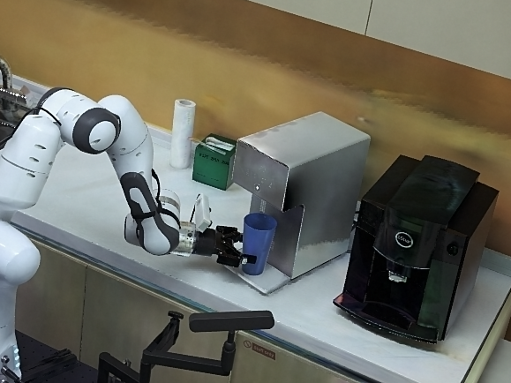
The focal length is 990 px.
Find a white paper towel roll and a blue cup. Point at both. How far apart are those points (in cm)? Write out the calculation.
White paper towel roll: pixel (183, 131), depth ≈ 301.7 cm
Blue cup: pixel (259, 230), depth ≈ 250.1 cm
Difference in the image plane ≈ 34.3 cm
Depth difference = 301.7 - 250.1 = 51.6 cm
Straight-line distance = √(difference in the image plane² + depth difference²) = √(34.3² + 51.6²) = 62.0 cm
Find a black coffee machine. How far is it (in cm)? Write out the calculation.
Pixel: (386, 285)
Opposite edges: (392, 333), (441, 159)
Size in pixels = √((441 - 392)² + (333 - 159)²) = 181 px
Actual size ≈ 47.7 cm
Distance from the camera = focal length · actual size / size in pixels = 990 · 47.7 / 181 = 260.9 cm
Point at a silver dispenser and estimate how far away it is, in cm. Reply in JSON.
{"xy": [283, 164], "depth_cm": 238.2}
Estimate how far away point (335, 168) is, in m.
2.530
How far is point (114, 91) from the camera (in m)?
3.250
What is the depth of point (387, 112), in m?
2.817
